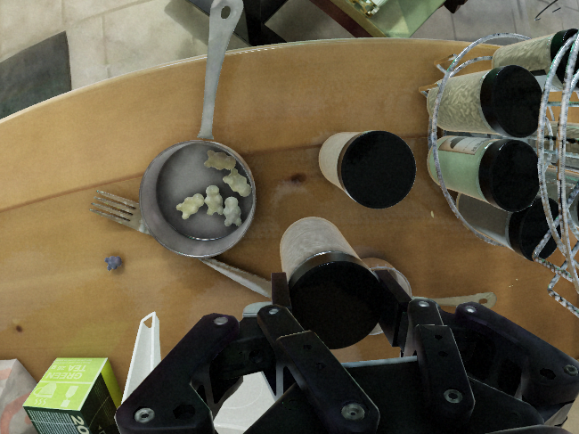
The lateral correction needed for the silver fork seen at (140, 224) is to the left.
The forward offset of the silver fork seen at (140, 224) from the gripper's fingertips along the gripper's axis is 4.7in.
